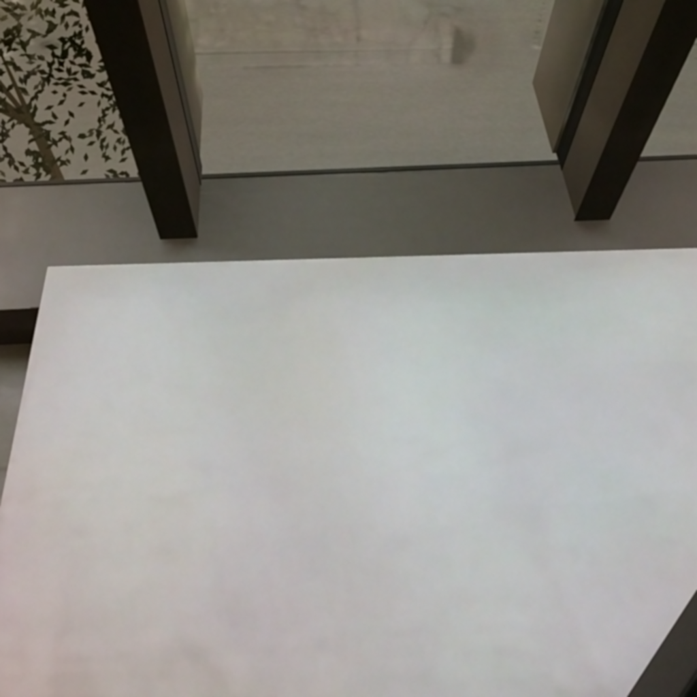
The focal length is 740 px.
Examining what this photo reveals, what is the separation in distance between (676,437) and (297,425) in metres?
0.232

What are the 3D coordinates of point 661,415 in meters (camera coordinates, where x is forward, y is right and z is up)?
(0.463, 0.194, -0.042)

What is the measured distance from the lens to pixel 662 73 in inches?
43.34

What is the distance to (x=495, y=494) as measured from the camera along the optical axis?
435 millimetres

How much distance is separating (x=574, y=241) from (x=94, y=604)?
3.778ft

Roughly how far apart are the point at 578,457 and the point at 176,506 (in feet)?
0.787

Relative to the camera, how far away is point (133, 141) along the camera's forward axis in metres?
1.146

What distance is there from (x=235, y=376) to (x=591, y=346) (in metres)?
0.232

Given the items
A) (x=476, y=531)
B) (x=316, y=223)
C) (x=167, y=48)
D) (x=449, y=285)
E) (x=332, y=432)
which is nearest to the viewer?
(x=476, y=531)

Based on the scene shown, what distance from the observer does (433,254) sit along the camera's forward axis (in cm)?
133.8

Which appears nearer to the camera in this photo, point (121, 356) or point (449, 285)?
point (121, 356)

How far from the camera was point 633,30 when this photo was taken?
110.6cm

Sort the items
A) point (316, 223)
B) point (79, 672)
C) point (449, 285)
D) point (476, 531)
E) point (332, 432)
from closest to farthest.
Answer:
point (79, 672)
point (476, 531)
point (332, 432)
point (449, 285)
point (316, 223)

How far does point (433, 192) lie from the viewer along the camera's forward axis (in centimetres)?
141.5

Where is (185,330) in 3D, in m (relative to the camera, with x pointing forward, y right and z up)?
(0.490, -0.107, 0.012)

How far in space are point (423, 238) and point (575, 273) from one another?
0.852 meters

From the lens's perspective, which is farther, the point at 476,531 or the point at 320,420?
the point at 320,420

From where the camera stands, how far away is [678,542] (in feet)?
1.384

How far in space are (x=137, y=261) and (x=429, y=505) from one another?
1.016m

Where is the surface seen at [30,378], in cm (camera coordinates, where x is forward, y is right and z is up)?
(47.0, -20.1, -1.9)

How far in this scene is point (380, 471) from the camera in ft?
1.448

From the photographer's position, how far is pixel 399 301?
1.653 feet

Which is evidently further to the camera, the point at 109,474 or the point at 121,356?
the point at 121,356
